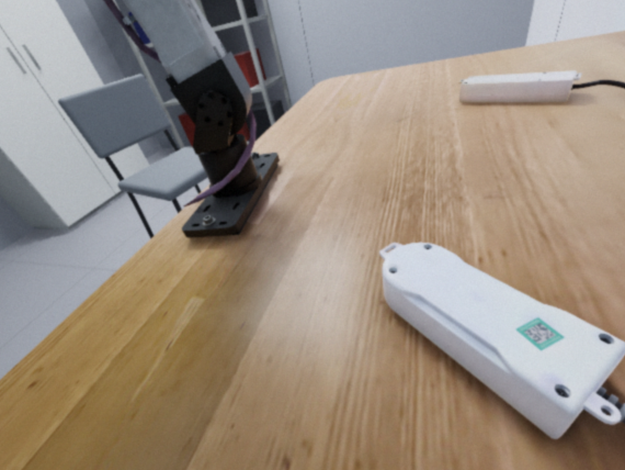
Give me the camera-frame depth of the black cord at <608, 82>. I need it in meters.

0.424 m

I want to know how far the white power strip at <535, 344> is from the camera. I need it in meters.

0.147 m

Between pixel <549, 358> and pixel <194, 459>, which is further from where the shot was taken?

pixel <194, 459>

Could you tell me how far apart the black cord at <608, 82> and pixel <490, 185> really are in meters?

0.294 m

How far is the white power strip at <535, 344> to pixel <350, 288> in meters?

0.128 m

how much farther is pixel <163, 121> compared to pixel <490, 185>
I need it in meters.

1.251 m

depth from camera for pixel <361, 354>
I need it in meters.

0.198 m

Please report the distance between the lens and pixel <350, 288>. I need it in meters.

0.246 m

